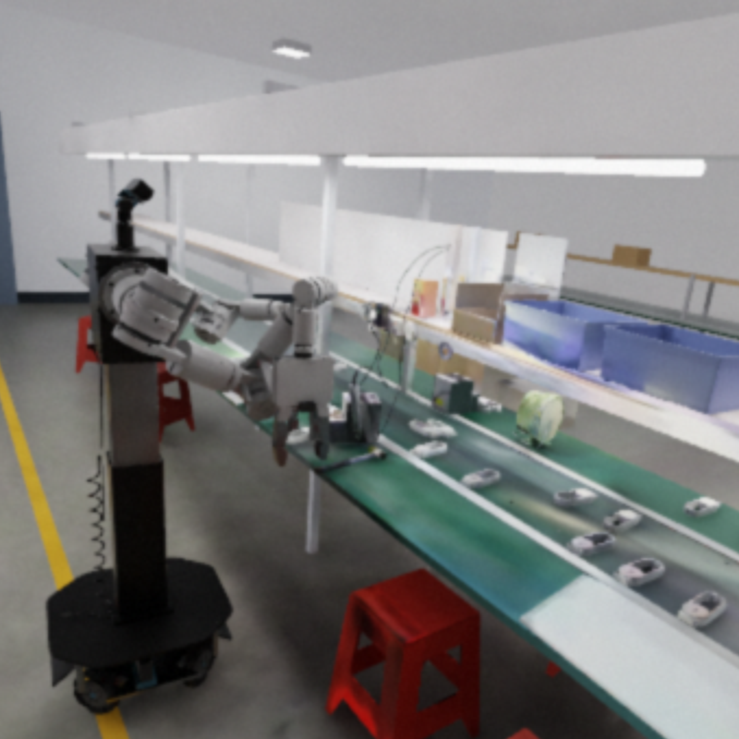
Q: The carton @ (476, 319) is further than the blue bin @ (696, 358) by how much (feet)? Return JSON.
A: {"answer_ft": 2.0}
Q: The surface at (382, 273) is further than the surface at (535, 88) by how much (feet)? Return JSON.
A: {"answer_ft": 4.7}
Q: The surface at (733, 384) is further than the surface at (676, 70) by how much (feet)? Return JSON.
A: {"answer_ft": 1.0}
Q: The surface at (62, 474) is further than the surface at (578, 628) by how much (feet)? Return JSON.
A: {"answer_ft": 7.7}
Q: What distance separates the carton @ (476, 319) from the blue bin @ (696, 358) (feet)? Return JSON.
A: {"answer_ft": 2.4}
Q: Give me the range from the camera to the surface at (519, 92). Answer in feet. Return JSON.
A: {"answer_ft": 4.3}
Q: How far do you reckon the surface at (519, 92) is from the surface at (676, 70) (feet)? Return JSON.
A: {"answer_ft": 1.2}
